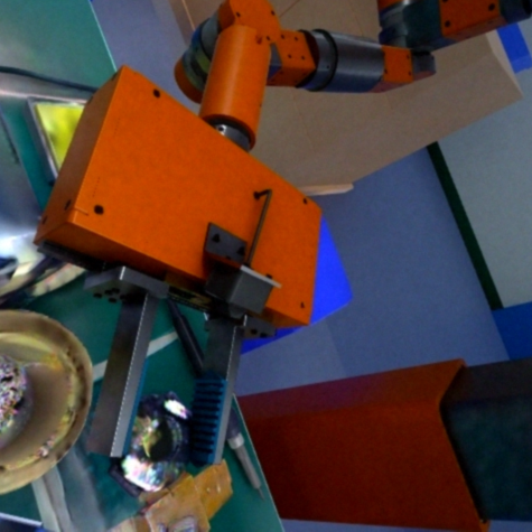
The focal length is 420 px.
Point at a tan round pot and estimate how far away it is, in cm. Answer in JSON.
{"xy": [0, 404], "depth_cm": 25.4}
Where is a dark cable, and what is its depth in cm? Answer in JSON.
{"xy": [14, 71], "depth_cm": 33.9}
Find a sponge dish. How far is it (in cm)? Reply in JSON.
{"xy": [33, 126], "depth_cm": 33.5}
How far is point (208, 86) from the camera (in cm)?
27.3
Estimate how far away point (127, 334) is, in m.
0.20
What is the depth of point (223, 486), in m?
0.38
